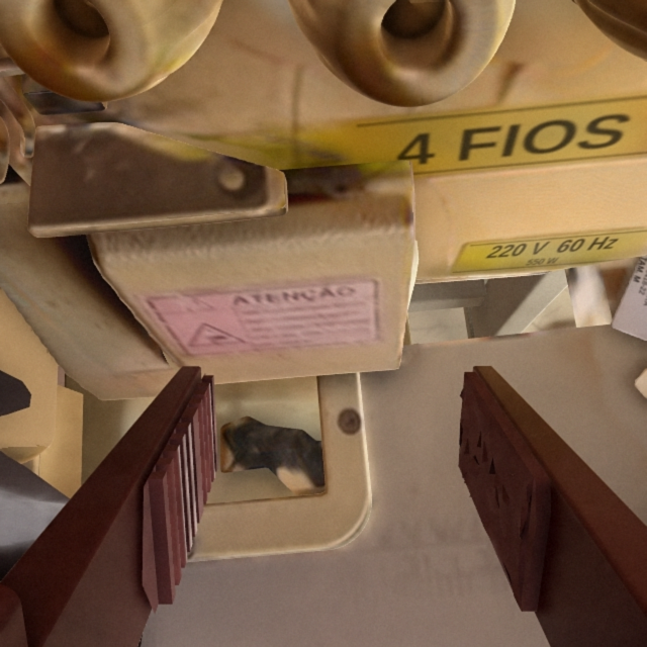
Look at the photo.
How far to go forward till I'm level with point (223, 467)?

13.4 cm

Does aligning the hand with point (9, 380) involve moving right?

no

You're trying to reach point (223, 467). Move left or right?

left

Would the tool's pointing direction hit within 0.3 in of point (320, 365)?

no

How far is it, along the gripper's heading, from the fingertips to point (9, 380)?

2.8 cm

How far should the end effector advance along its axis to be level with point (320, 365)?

8.5 cm

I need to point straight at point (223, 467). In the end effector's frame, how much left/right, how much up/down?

4.7 cm left, 8.4 cm down

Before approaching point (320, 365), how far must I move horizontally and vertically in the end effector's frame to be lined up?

0.4 cm left, 1.8 cm down

